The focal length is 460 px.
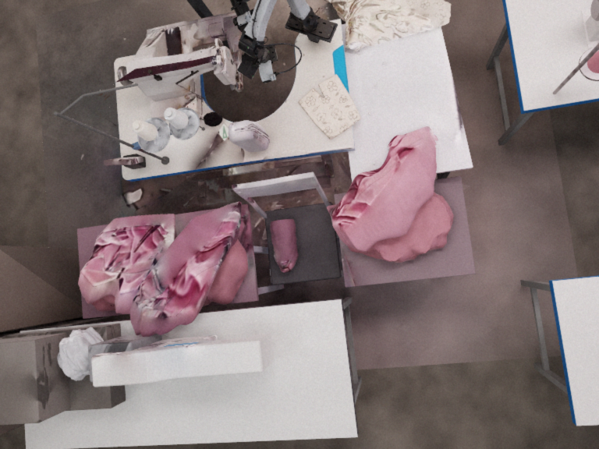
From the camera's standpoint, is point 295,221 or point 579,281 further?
point 295,221

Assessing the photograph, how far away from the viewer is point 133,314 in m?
1.986

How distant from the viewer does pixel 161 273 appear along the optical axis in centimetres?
200.0

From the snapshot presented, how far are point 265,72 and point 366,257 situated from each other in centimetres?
90.4

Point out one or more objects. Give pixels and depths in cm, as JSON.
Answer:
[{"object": "thread cone", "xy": [146, 134], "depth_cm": 175.3}, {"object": "thread stand", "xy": [164, 132], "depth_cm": 184.2}, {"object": "pink garments", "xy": [186, 298], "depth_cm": 196.5}]

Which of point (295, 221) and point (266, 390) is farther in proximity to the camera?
point (295, 221)

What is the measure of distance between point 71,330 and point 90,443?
0.538 m

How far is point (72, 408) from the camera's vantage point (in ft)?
6.640

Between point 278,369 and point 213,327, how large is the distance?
343mm

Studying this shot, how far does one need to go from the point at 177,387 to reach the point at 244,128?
117.6 cm

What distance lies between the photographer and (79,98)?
145.5 centimetres

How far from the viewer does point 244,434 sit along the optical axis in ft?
6.463

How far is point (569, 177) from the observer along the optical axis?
247.8 cm

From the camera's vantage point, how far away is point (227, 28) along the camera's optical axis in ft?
6.883

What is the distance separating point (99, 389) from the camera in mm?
2004

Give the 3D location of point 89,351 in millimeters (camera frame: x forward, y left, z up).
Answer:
(1869, 854, -518)

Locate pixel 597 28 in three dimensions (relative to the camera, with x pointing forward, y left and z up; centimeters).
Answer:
(171.6, -111.3, 73.2)

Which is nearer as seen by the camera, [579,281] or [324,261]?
[579,281]
